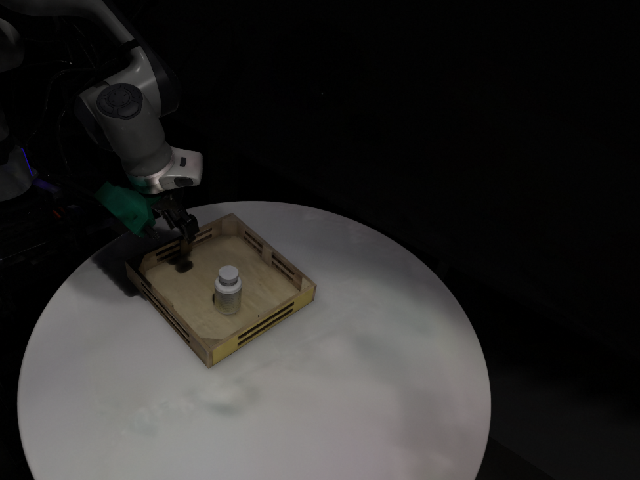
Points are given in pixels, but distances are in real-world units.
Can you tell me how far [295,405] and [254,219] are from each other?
52.8cm

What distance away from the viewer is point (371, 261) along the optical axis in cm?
124.7

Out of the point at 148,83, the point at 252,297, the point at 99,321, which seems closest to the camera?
the point at 148,83

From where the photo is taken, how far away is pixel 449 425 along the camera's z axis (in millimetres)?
943

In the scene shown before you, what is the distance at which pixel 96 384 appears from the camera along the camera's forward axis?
0.909 meters

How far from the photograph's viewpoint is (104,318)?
1.017 meters

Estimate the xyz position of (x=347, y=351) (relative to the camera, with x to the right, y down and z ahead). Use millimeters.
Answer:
(56, 227, 1036)

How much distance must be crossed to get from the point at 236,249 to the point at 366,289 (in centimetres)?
32.1

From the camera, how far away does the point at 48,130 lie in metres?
1.563

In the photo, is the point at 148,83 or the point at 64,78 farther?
the point at 64,78

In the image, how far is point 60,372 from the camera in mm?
917

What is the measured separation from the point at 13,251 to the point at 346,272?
30.10 inches

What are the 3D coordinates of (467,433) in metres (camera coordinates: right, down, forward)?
(0.271, 0.355, 0.937)

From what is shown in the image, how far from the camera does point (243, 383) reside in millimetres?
951

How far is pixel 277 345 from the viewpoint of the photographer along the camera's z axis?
3.359 feet

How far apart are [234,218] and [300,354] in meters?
0.380

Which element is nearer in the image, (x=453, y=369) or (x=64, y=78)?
(x=453, y=369)
